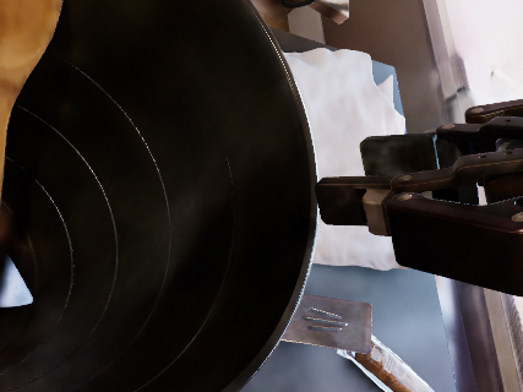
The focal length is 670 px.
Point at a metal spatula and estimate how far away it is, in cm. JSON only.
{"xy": [355, 338], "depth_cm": 66.2}
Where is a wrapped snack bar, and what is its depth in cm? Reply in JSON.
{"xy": [383, 361], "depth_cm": 70.9}
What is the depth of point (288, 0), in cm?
87.9
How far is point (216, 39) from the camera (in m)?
0.383
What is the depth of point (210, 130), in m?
0.407
